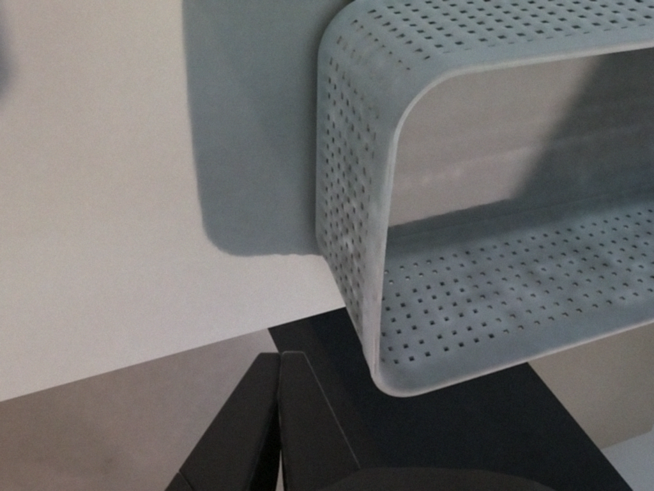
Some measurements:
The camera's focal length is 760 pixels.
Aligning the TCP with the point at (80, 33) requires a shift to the left.
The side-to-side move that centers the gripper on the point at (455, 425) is 0.100 metres right.
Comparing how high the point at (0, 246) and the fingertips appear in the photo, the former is higher.
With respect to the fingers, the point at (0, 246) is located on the left.
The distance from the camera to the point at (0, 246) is 0.207 metres.
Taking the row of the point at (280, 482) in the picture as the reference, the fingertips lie above it.
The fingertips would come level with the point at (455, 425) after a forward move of 0.262 metres.
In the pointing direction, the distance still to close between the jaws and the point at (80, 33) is 0.075 metres.
